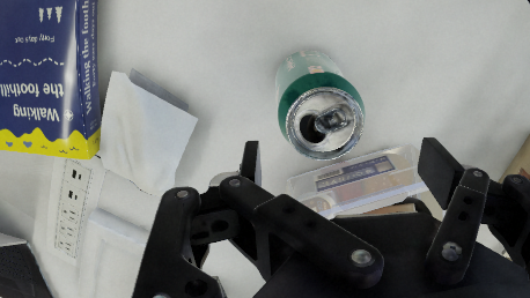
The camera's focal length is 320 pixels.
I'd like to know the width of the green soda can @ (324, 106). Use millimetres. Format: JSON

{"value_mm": 61}

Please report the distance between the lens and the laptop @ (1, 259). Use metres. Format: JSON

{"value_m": 0.43}

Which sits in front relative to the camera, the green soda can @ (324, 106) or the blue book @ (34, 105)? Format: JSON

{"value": "green soda can"}

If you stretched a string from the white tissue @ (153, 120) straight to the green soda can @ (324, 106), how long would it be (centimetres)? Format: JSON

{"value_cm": 18}

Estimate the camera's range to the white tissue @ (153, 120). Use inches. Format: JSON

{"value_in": 12}

